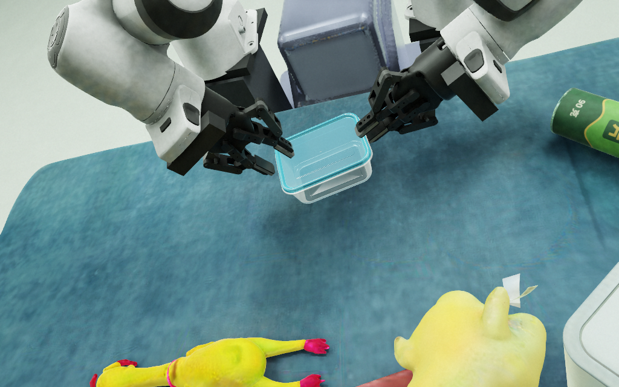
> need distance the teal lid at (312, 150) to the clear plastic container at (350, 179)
About 76 millimeters.
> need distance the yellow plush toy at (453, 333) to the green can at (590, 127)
About 338 millimeters.
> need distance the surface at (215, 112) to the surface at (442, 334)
About 390 millimeters.
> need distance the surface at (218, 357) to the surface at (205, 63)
About 644 millimeters.
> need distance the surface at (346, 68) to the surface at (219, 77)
About 266 millimeters.
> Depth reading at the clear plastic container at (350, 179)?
About 781 millimeters.
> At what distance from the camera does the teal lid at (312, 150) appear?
I'd say 805 millimeters.
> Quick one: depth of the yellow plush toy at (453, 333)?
That's 522 millimeters.
